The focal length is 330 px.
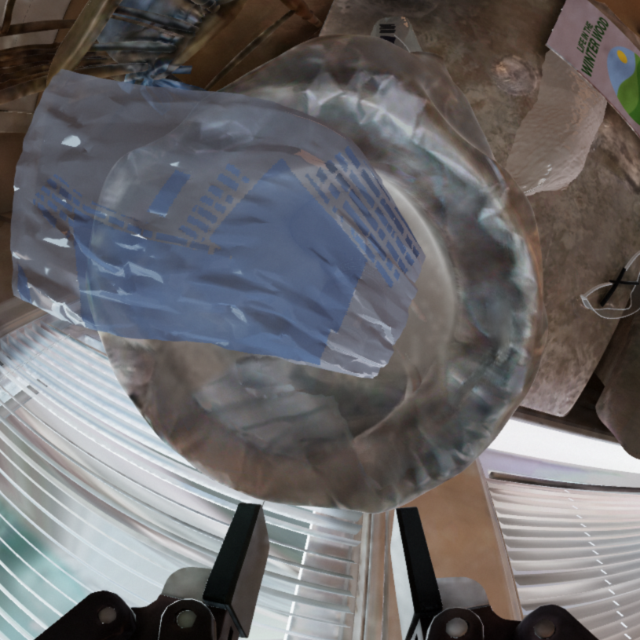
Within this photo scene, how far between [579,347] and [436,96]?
1.443 feet

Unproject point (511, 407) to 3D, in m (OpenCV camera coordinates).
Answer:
(0.089, 0.041, 0.130)

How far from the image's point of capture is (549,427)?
18.65 inches

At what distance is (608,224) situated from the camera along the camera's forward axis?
0.30 metres

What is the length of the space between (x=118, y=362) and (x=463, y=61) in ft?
1.48

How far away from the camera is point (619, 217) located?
295mm

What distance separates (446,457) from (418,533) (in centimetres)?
9.0

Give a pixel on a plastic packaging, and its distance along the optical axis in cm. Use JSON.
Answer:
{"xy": [118, 132], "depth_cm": 9.0}

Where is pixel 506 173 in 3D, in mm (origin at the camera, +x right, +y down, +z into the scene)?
(67, -54, 97)

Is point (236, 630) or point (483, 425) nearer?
point (236, 630)

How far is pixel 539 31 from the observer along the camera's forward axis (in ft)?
0.76

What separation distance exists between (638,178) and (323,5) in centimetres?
95.8

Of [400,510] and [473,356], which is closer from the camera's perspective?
[400,510]

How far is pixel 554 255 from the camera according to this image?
0.34 metres

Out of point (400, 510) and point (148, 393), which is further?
point (148, 393)

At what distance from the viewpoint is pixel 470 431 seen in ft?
0.47

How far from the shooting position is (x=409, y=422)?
19.0 cm

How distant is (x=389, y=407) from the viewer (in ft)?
0.65
